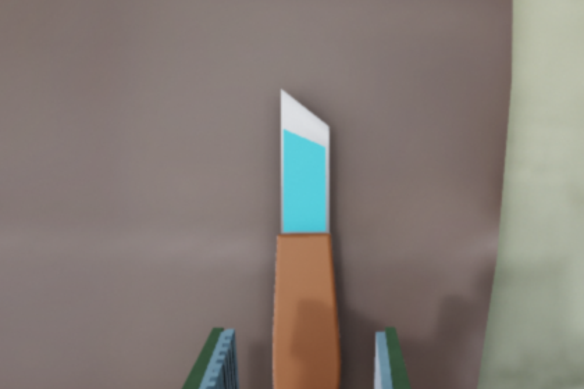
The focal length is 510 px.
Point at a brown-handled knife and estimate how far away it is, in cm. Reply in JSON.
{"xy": [313, 361], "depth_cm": 21.4}
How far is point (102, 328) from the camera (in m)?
0.22
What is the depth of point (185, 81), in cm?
22.5
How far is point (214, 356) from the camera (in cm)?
15.4
